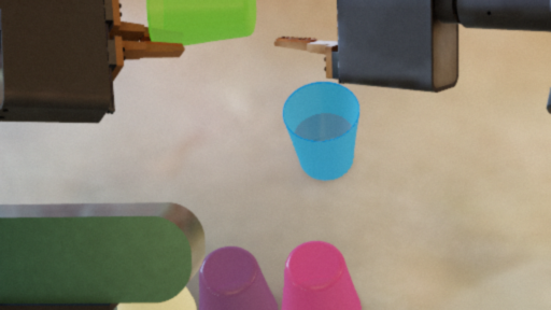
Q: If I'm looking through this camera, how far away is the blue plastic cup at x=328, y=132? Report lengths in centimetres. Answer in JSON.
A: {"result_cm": 146.1}
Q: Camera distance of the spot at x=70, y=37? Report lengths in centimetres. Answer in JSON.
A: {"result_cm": 113.8}
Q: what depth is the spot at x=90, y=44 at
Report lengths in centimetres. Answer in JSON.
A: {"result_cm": 114.3}
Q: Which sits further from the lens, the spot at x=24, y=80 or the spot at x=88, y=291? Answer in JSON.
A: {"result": "spot at x=24, y=80"}
